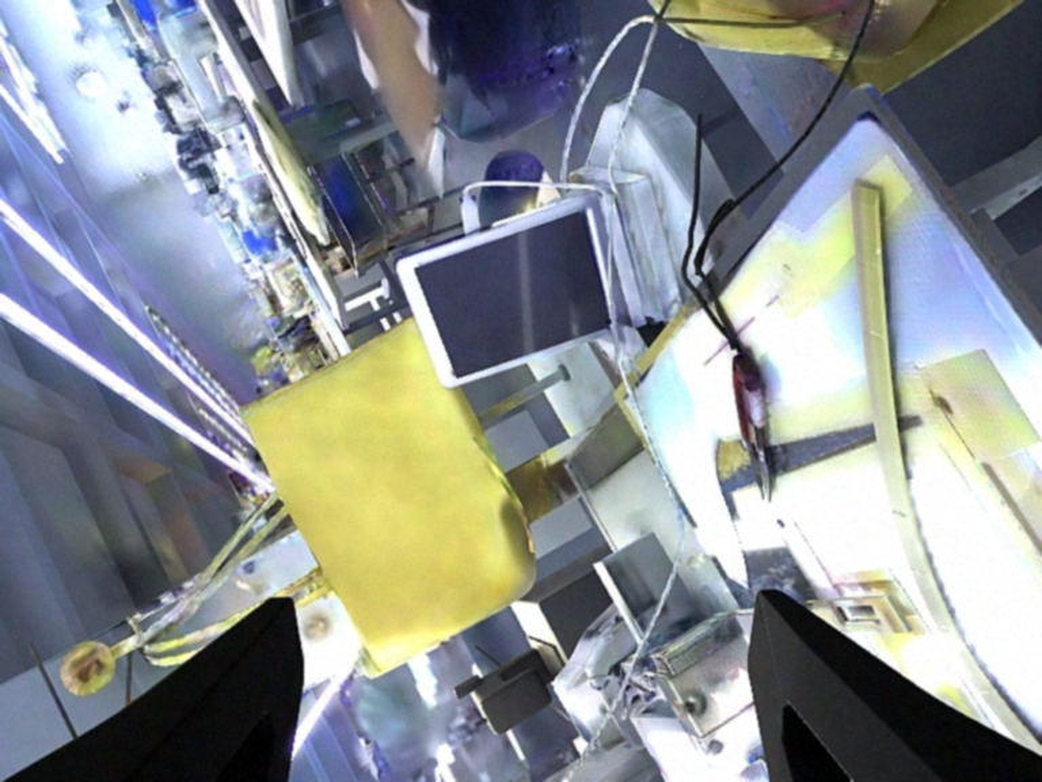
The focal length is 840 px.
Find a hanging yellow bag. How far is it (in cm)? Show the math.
Location: (430, 507)
Opposite edges: (145, 630), (489, 444)
Size in the image = sqrt((489 - 145)^2 + (630 - 444)^2) = 391 px
Real size ≈ 52.4 cm
Distance = focal length * real size / size in the image = 840 * 52.4 / 391 = 112.6 cm
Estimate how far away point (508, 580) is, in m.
1.040
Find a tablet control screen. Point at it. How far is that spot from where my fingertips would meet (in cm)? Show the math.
Where the fingertips would meet: pixel (525, 628), depth ≈ 11.5 cm
Tablet control screen: pixel (559, 283), depth ≈ 84.9 cm
Forward = object depth - fingertip depth = 84.9 - 11.5 = 73.4 cm
Right of the fingertips ≈ 3.9 cm
Down from the fingertips ≈ -14.2 cm
Distance = sqrt(forward^2 + right^2 + down^2) = sqrt(73.4^2 + 3.9^2 + (-14.2)^2) = 74.9 cm
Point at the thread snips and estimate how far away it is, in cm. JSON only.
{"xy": [749, 413], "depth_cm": 53.1}
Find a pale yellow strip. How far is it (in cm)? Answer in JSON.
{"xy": [867, 257], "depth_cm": 36.9}
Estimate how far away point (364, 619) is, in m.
1.093
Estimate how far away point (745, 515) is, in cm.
62.5
